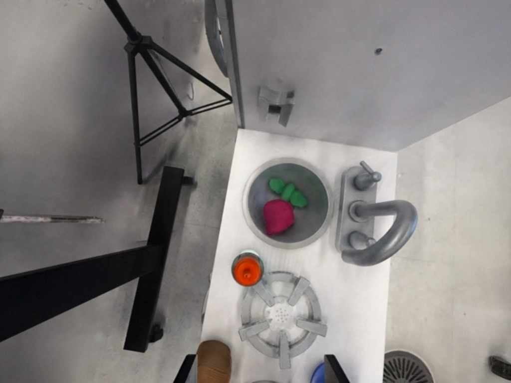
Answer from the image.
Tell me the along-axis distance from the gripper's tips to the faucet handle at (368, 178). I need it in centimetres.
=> 17.2 cm
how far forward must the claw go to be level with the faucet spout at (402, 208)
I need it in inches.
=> 2.8 in
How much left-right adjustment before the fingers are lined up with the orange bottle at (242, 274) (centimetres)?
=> left 2.0 cm
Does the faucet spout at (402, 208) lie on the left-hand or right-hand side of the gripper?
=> right
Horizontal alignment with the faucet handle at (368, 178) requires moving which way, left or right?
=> right
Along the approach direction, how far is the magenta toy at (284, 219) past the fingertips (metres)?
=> 0.229 m
